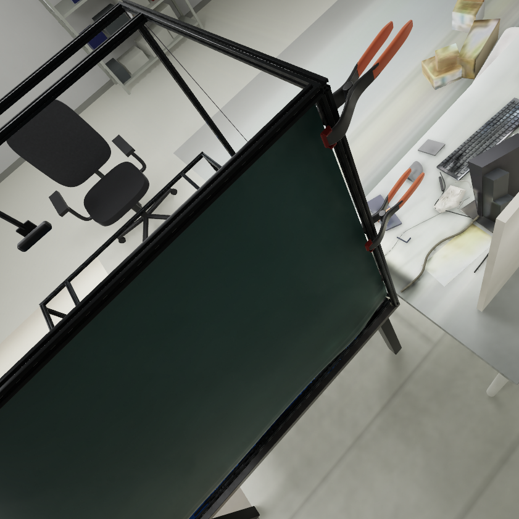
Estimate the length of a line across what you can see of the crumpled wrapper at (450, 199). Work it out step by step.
True span ≈ 13.1 cm
Endpoints: (440, 212), (460, 188)
Apparent span = sqrt((460 - 440)^2 + (212 - 188)^2) = 31 px
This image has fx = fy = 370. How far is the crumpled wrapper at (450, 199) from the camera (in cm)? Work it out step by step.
Depth = focal length * true span / apparent span = 370 * 13.1 / 31 = 156.4 cm
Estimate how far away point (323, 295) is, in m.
0.955
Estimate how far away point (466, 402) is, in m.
1.760
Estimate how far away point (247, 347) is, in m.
0.841
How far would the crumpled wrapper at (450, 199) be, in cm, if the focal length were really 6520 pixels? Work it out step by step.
Depth = focal length * true span / apparent span = 6520 * 13.1 / 31 = 2755.2 cm
